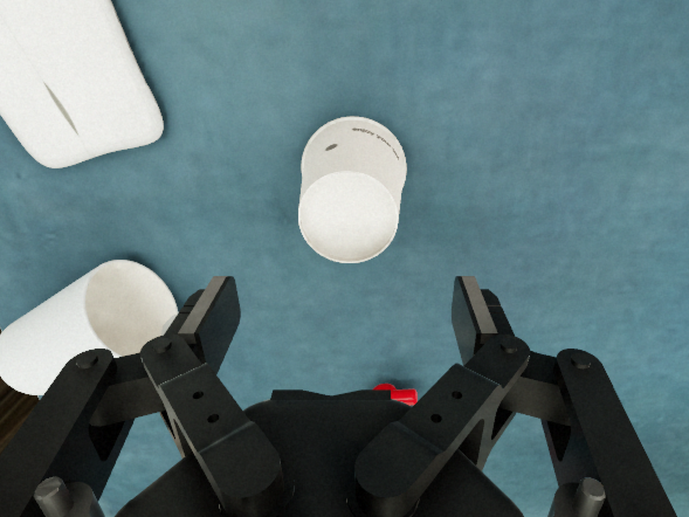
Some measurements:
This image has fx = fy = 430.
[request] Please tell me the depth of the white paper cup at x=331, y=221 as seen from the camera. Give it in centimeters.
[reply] It's 23.5 centimeters away.
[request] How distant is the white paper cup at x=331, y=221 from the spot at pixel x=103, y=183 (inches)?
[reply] The distance is about 7.5 inches.
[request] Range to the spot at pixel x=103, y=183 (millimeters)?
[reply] 321 millimeters or so.
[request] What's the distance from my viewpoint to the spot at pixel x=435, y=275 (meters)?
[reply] The depth is 0.343 meters.
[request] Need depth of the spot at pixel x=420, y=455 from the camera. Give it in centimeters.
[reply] I'd estimate 8.4 centimeters.
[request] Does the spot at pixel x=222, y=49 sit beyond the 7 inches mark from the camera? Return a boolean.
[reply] True
